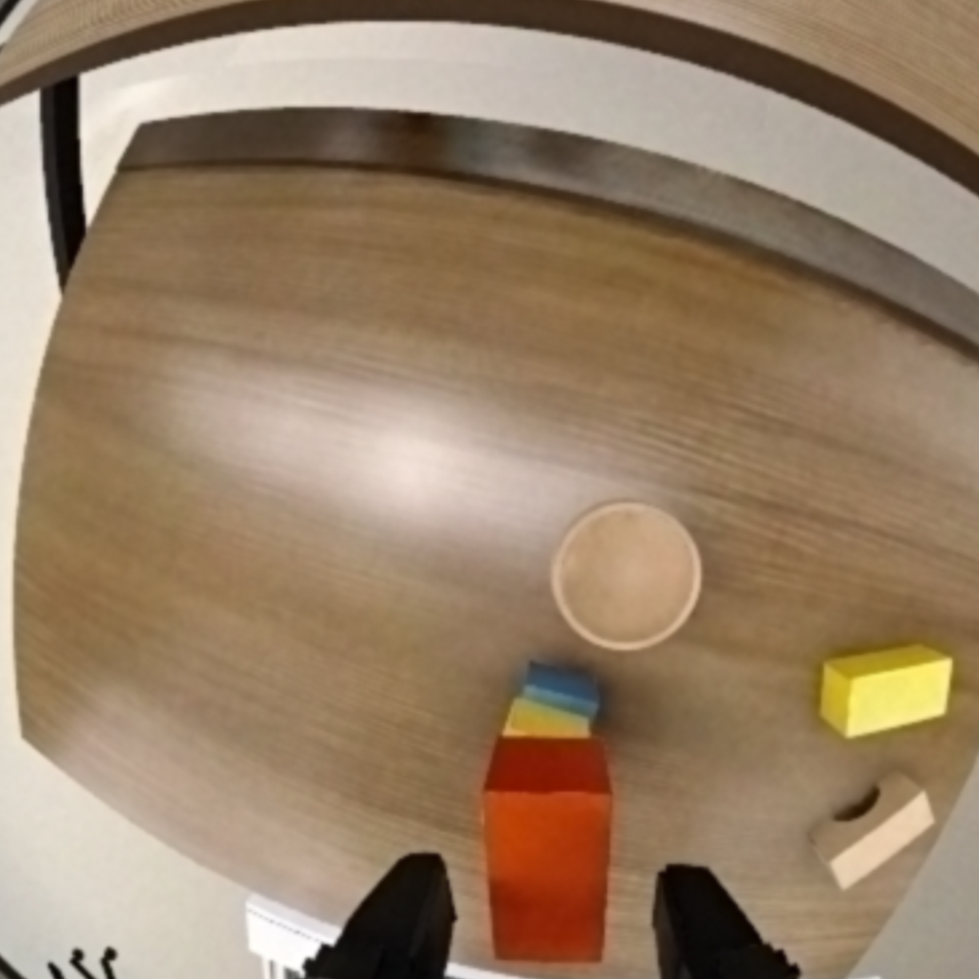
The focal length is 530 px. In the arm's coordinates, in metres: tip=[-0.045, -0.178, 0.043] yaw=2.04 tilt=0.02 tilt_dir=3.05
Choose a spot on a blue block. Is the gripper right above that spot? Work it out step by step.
Blue block: at (581, 691)
Spot straight below the gripper: (553, 837)
Gap right in the image ≈ 0.010 m
Gap up in the image ≈ 0.022 m
Image right, in the arm's axes = (cos(yaw), sin(yaw)) = (cos(2.04), sin(2.04)) = (-0.452, 0.892)
Image up, in the arm's axes = (-sin(yaw), cos(yaw)) = (-0.892, -0.452)
Move = gap right × image right + gap up × image up = 0.010 × (-0.452, 0.892) + 0.022 × (-0.892, -0.452) = (-0.024, -0.001) m
New position = tip + move = (-0.045, -0.178) + (-0.024, -0.001) = (-0.069, -0.179) m
Length of the move = √((-0.024)² + (-0.001)²) = 0.024 m
Lined up (within 0.02 m)? 0.024 ≥ 0.02, so no
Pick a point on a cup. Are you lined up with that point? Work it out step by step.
Cup: at (629, 568)
Spot straight below the gripper: (553, 837)
Gap right in the image ≈ 0.028 m
Gap up in the image ≈ 0.072 m
Image right, in the arm's axes = (cos(yaw), sin(yaw)) = (cos(2.04), sin(2.04)) = (-0.452, 0.892)
Image up, in the arm's axes = (-sin(yaw), cos(yaw)) = (-0.892, -0.452)
Move = gap right × image right + gap up × image up = 0.028 × (-0.452, 0.892) + 0.072 × (-0.892, -0.452) = (-0.077, -0.008) m
New position = tip + move = (-0.045, -0.178) + (-0.077, -0.008) = (-0.122, -0.186) m
Length of the move = √((-0.077)² + (-0.008)²) = 0.077 m
Lined up (within 0.02 m)? 0.077 ≥ 0.02, so no
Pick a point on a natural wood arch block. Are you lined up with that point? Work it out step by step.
Natural wood arch block: at (833, 849)
Spot straight below the gripper: (553, 837)
Gap right in the image ≈ 0.139 m
Gap up in the image ≈ -0.077 m
Image right, in the arm's axes = (cos(yaw), sin(yaw)) = (cos(2.04), sin(2.04)) = (-0.452, 0.892)
Image up, in the arm's axes = (-sin(yaw), cos(yaw)) = (-0.892, -0.452)
Move = gap right × image right + gap up × image up = 0.139 × (-0.452, 0.892) + (-0.077) × (-0.892, -0.452) = (0.006, 0.159) m
New position = tip + move = (-0.045, -0.178) + (0.006, 0.159) = (-0.039, -0.019) m
Length of the move = √(0.006² + 0.159²) = 0.159 m
Lined up (within 0.02 m)? 0.159 ≥ 0.02, so no
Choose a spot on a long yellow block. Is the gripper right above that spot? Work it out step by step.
Long yellow block: at (910, 680)
Spot straight below the gripper: (553, 837)
Gap right in the image ≈ 0.161 m
Gap up in the image ≈ 0.017 m
Image right, in the arm's axes = (cos(yaw), sin(yaw)) = (cos(2.04), sin(2.04)) = (-0.452, 0.892)
Image up, in the arm's axes = (-sin(yaw), cos(yaw)) = (-0.892, -0.452)
Move = gap right × image right + gap up × image up = 0.161 × (-0.452, 0.892) + 0.017 × (-0.892, -0.452) = (-0.088, 0.136) m
New position = tip + move = (-0.045, -0.178) + (-0.088, 0.136) = (-0.133, -0.042) m
Length of the move = √((-0.088)² + 0.136²) = 0.162 m
Lined up (within 0.02 m)? 0.162 ≥ 0.02, so no
